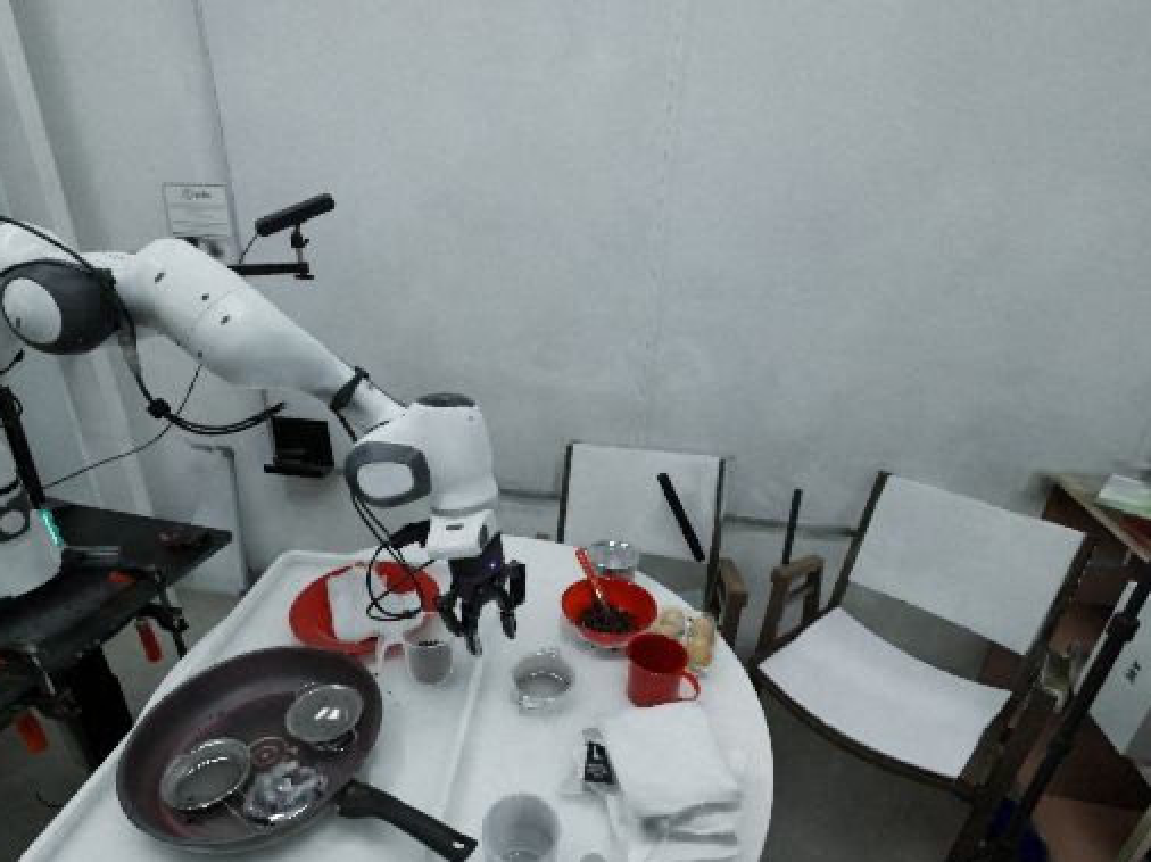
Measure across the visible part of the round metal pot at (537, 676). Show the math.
Actual span ~ 10.1 cm
Opposite edges: (509, 681), (575, 681)
Span in the image = 575 - 509 = 66 px
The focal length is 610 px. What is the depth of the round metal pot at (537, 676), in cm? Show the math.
Distance = focal length * actual span / span in the image = 610 * 10.1 / 66 = 93.3 cm
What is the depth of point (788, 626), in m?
1.905
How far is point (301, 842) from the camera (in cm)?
71.3
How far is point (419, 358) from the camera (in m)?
1.793
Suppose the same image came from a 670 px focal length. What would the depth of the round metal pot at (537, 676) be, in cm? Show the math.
Distance = focal length * actual span / span in the image = 670 * 10.1 / 66 = 102.5 cm
